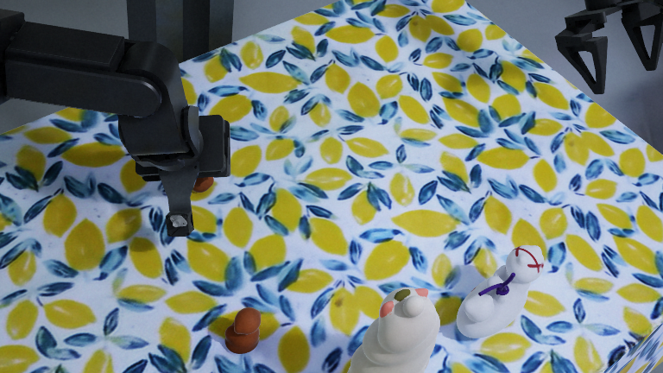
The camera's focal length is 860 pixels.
Based on this photo, what's the distance between the white cat figurine located at [522, 268] and the small brown figurine located at [240, 331]? Use cm. -> 32.0 cm
Tell me if the tall white figurine located at [383, 352] is nearer to the camera than 30 cm. -> no
Estimate the distance from the camera to the white cat figurine located at [522, 268]. Use cm. -> 96.5 cm
Say the depth of the small brown figurine located at [240, 331]. Use cm. -> 92.4 cm
How far back from the lens is the spot at [194, 158]? Use cm. -> 97.1 cm
closer to camera: the spot at [156, 135] or the spot at [209, 22]? -> the spot at [156, 135]
the depth at the spot at [18, 67]? Use cm. -> 82.4 cm
What's the camera depth reading for the spot at [33, 41]? Use cm. -> 84.2 cm
